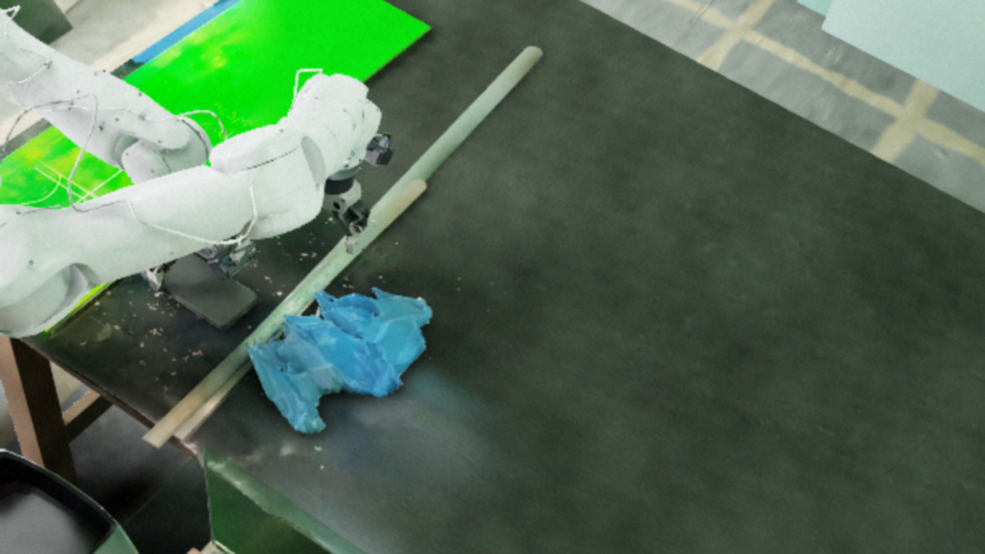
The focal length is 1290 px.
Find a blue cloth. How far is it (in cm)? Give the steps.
Pixel: (372, 358)
Opposite edges: (263, 389), (426, 304)
Span in the image = sqrt((426 - 263)^2 + (389 - 304)^2) = 184 px
True span: about 28.5 cm
Distance from the camera = focal length * true span / span in the image = 1290 * 28.5 / 184 = 199.8 cm
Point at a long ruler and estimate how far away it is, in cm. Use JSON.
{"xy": [431, 162], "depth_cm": 220.0}
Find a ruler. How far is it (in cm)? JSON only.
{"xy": [385, 214], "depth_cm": 209.9}
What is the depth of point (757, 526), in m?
1.836
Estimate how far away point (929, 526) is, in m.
1.888
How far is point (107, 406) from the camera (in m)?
2.507
